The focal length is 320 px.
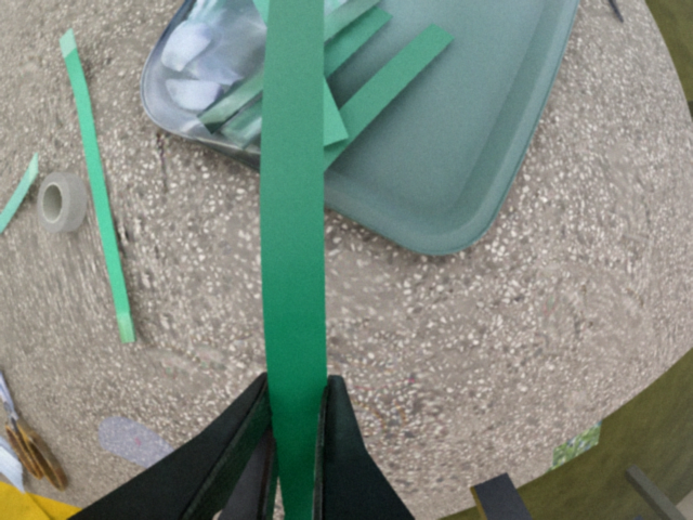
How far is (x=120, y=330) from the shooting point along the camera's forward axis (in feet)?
0.531

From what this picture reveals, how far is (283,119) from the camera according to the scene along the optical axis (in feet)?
0.244

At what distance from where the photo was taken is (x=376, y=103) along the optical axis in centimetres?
14.3

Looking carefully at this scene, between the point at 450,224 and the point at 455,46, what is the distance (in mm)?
106

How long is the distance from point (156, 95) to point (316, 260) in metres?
0.144

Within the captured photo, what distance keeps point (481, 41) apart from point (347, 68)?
0.274 ft

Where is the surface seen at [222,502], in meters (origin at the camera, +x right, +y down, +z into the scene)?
(-0.022, 0.044, 0.043)

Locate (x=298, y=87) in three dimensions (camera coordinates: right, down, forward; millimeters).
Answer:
(-13, -45, 74)

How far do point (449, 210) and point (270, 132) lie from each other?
0.113 meters

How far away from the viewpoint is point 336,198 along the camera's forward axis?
0.146 m

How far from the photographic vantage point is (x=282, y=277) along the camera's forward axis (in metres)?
0.078

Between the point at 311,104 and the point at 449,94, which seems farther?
the point at 449,94

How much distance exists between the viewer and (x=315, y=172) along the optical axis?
0.253 ft

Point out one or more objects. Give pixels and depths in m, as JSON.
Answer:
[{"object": "translucent protractor", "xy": [148, 449], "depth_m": 0.192}, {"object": "strip offcut", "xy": [227, 106], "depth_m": 0.139}, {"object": "tape roll", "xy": [73, 197], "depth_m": 0.148}, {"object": "light green strip", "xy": [82, 103], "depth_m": 0.148}, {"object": "gold handled scissors", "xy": [36, 439], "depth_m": 0.194}]

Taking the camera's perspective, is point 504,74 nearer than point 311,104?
No

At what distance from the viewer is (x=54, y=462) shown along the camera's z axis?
201 mm

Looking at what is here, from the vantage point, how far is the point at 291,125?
2.95 inches
